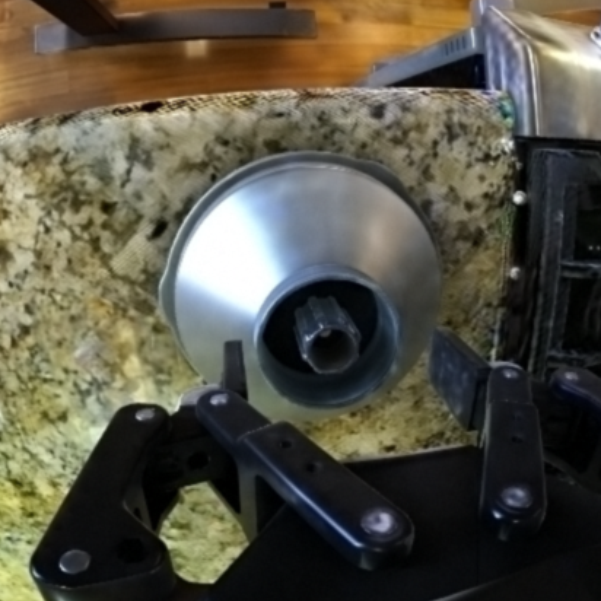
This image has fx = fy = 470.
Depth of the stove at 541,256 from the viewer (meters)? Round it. 0.24 m
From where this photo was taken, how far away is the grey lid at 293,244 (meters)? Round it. 0.18 m
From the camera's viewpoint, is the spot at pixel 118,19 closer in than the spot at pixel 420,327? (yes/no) No
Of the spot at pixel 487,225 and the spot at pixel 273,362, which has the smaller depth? The spot at pixel 273,362
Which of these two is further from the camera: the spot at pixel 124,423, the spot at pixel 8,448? The spot at pixel 8,448
